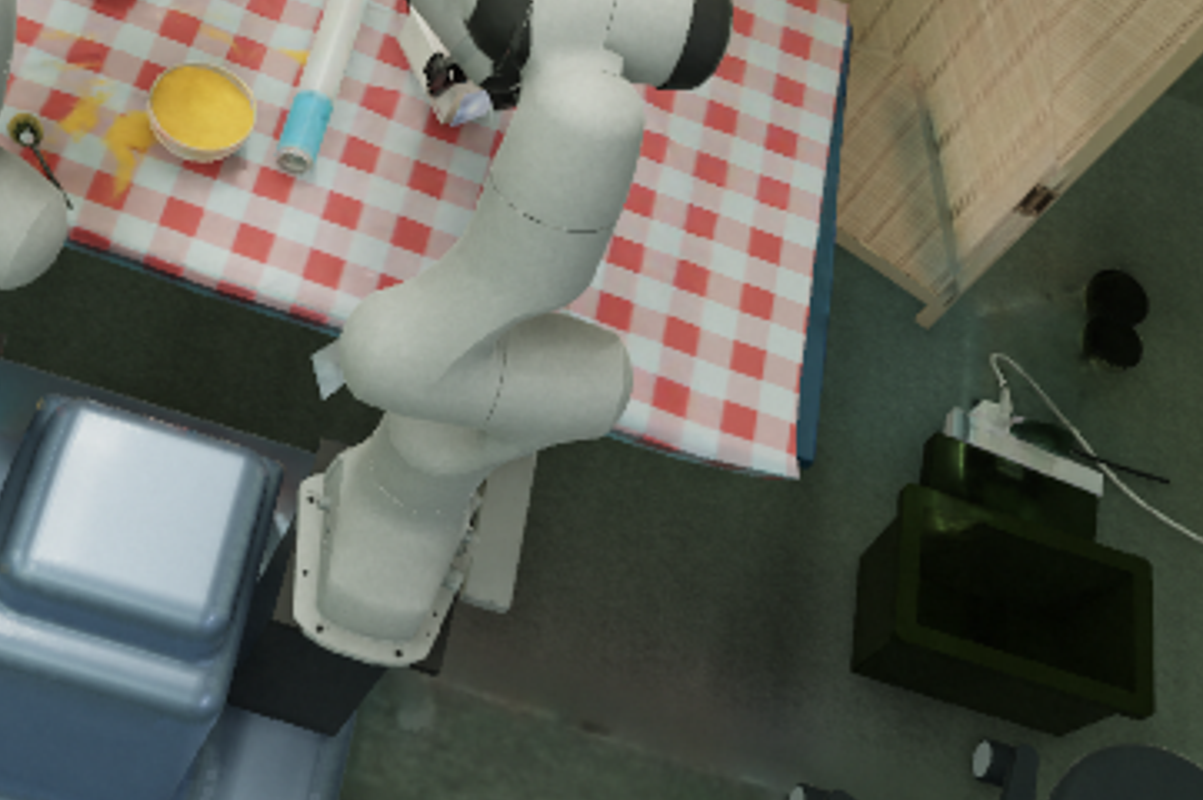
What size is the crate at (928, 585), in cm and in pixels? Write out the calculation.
Physical size ≈ 43.1 cm
Edges: (857, 570), (1152, 662)
Size in pixels = √((1152 - 857)² + (662 - 570)²) = 309 px
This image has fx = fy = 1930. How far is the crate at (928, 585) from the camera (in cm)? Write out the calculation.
Distance from the camera = focal length × physical size / size in pixels = 1930 × 43.1 / 309 = 269.2 cm
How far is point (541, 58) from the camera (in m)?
1.49
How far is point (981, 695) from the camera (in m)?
2.83
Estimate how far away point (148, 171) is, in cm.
207.2
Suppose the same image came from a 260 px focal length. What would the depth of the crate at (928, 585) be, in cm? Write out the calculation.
Distance from the camera = focal length × physical size / size in pixels = 260 × 43.1 / 309 = 36.3 cm
